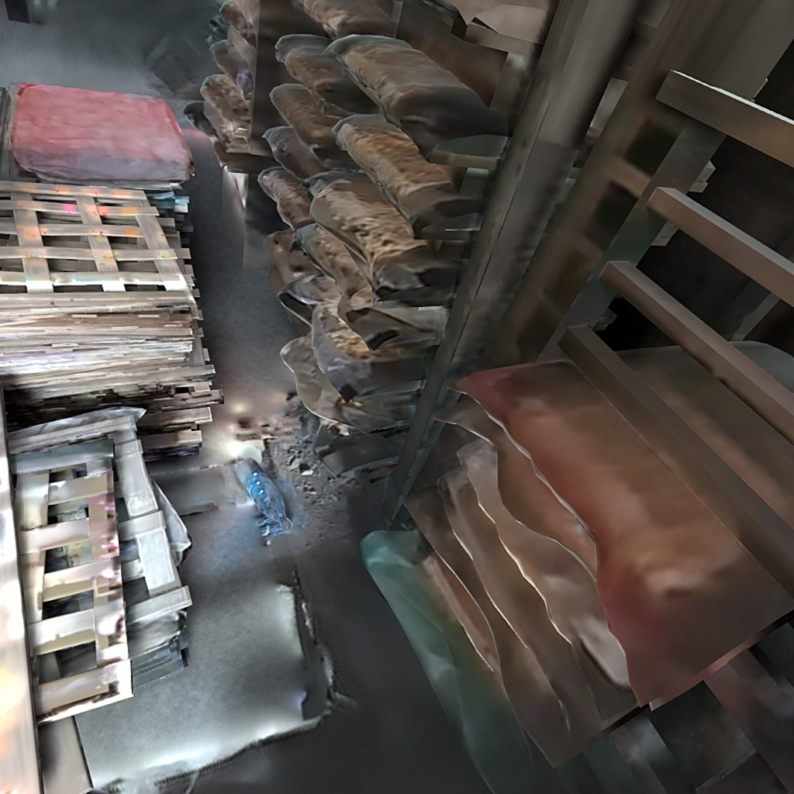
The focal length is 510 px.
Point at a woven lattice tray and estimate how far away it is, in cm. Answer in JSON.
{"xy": [77, 697], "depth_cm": 52.8}
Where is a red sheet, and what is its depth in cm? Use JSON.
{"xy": [105, 133], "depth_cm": 123.6}
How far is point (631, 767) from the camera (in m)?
0.557
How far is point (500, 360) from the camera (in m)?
0.628
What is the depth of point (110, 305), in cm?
73.3
